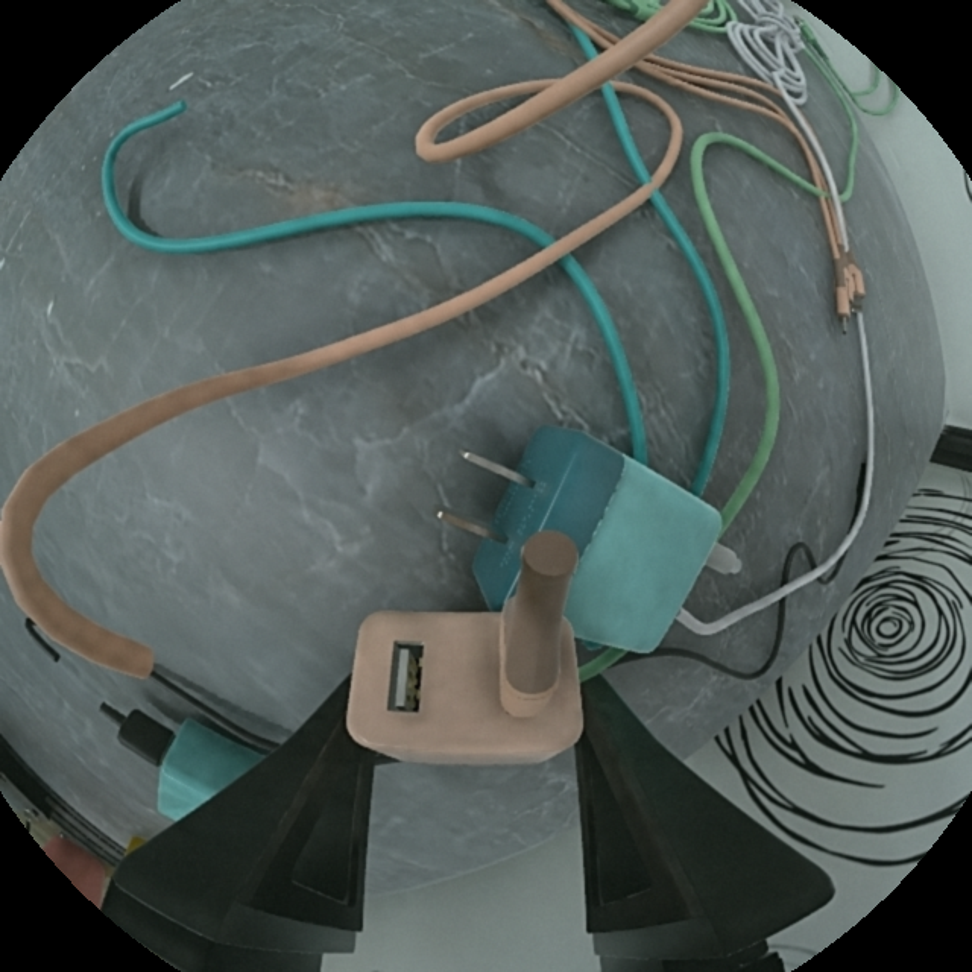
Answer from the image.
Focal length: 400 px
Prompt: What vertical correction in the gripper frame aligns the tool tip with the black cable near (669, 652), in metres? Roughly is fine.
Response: 0.01 metres down

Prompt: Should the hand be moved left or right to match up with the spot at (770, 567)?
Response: right

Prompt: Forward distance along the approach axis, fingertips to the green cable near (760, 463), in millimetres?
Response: approximately 16 millimetres

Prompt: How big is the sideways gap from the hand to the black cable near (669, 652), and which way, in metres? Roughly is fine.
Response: 0.07 metres right

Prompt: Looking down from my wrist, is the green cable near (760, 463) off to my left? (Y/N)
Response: N

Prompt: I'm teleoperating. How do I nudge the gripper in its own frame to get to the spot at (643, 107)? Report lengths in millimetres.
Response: 55 millimetres right; 168 millimetres up; 61 millimetres forward

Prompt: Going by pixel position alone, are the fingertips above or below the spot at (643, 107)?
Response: below

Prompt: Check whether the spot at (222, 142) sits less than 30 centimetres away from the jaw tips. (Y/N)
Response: Y

